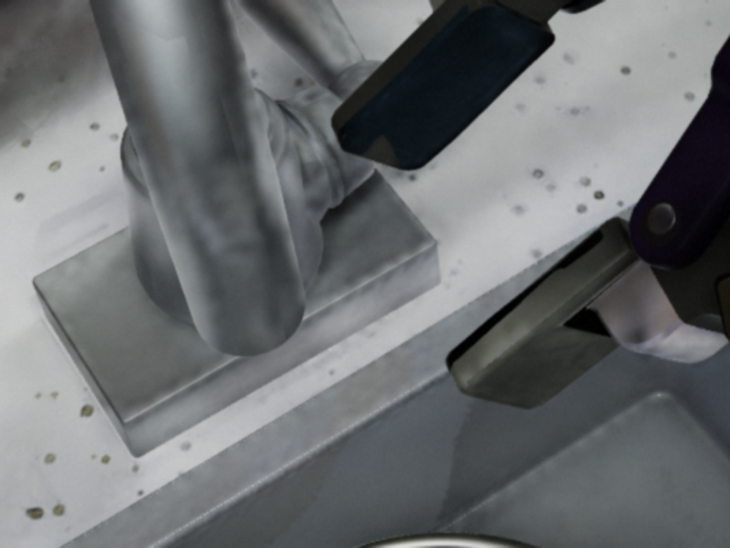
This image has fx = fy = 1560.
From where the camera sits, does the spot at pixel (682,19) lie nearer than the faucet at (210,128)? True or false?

false

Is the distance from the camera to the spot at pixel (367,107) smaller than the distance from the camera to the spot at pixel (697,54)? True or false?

true

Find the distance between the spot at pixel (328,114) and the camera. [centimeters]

36.6 cm

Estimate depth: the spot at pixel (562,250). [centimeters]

40.4 cm

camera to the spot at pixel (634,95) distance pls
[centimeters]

43.2 cm

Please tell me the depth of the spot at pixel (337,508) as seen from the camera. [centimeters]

40.1 cm

